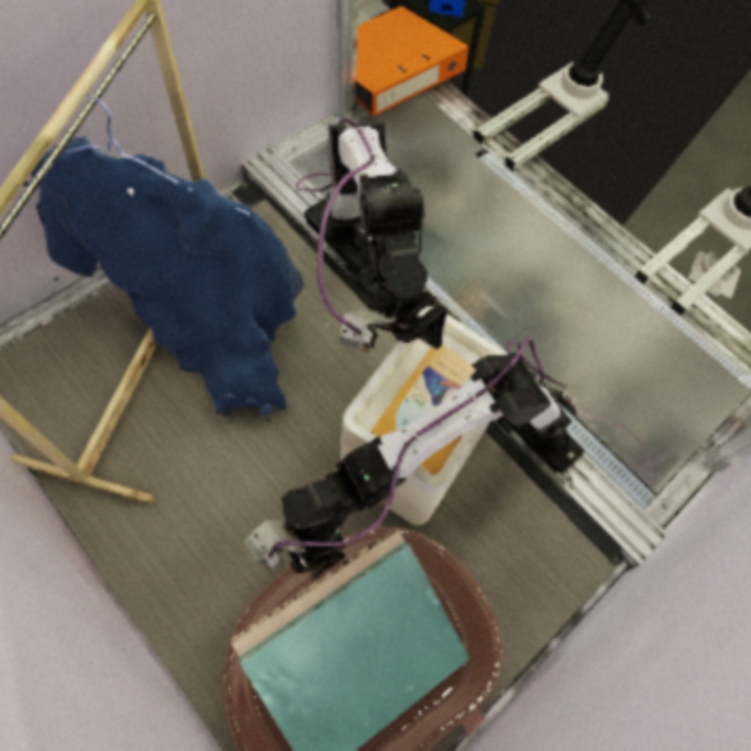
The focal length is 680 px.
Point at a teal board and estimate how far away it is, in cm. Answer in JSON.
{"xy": [333, 699], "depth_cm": 107.0}
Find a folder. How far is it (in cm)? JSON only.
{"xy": [360, 559], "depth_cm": 110.6}
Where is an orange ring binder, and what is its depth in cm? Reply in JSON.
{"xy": [413, 45], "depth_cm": 179.6}
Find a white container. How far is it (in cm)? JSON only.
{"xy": [379, 409], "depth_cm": 111.9}
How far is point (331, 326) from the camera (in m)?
1.456
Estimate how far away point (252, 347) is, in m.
1.269
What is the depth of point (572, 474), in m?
1.357
